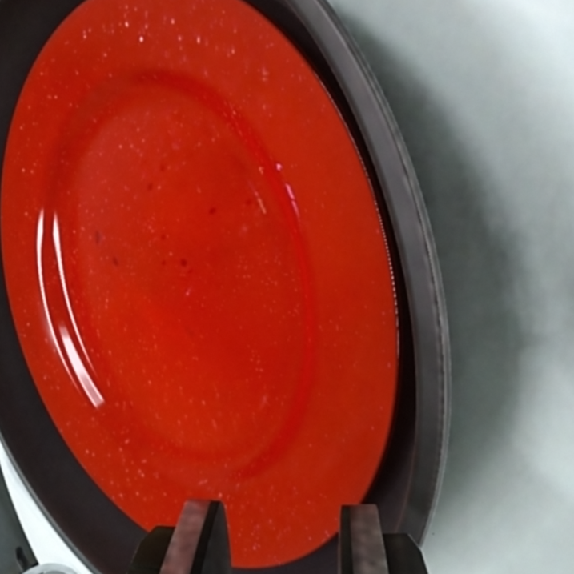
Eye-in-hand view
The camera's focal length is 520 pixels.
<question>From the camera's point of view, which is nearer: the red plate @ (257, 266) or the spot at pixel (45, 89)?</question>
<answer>That would be the red plate @ (257, 266).</answer>
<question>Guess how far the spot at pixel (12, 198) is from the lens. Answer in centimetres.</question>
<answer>26.7 cm.</answer>
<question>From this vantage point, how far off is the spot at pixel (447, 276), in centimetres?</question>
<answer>Estimated at 14.9 cm.</answer>
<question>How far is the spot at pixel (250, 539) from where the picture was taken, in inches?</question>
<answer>The depth is 7.7 in.</answer>
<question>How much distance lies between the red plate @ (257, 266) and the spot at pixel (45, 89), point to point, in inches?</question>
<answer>About 5.9 in.</answer>
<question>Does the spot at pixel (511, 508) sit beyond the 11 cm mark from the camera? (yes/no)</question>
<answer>yes</answer>
